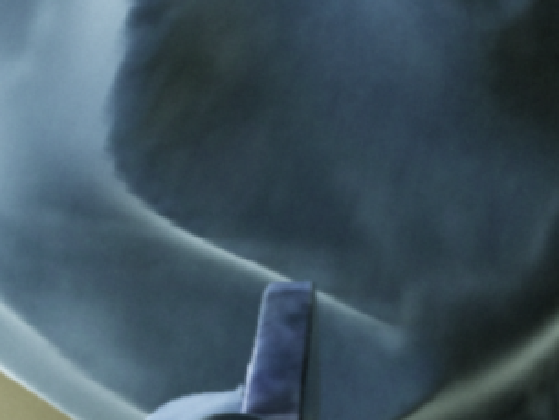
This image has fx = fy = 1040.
distance from the spot at pixel column 98, row 235 to the spot at pixel column 81, row 125 in m?
Roughly 0.021 metres in a straight line.
How far apart, point to point, are the spot at pixel column 4, row 325 and the spot at pixel column 376, row 380 in m?
It's about 0.084 metres.
For this photo, is the spot at pixel column 4, row 325 or the spot at pixel column 283, row 134 closer to the camera?
The spot at pixel column 283, row 134 is the nearer one.
What's the depth of the spot at pixel column 81, row 125 in this frame in m?
Depth: 0.188 metres.
Find the depth of the spot at pixel column 301, row 386. Use m.
It's 0.122 metres away.
